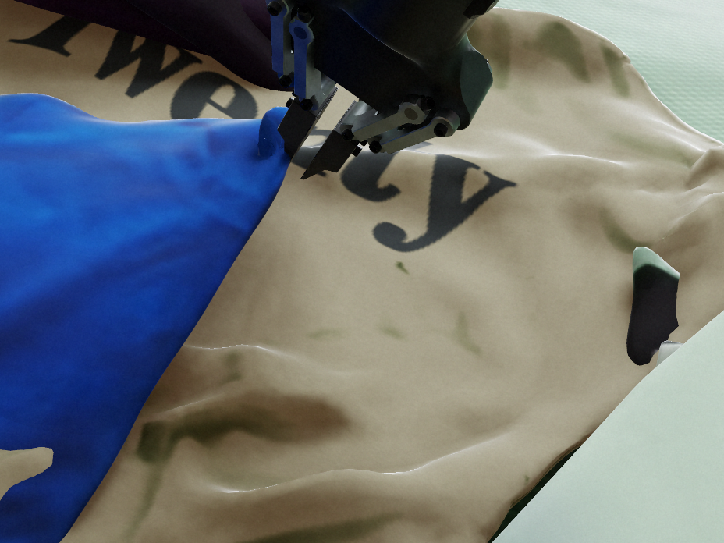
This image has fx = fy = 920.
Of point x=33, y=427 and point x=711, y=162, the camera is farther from point x=711, y=162.
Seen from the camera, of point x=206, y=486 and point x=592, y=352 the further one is point x=592, y=352.
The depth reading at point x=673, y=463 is 31.0 cm.
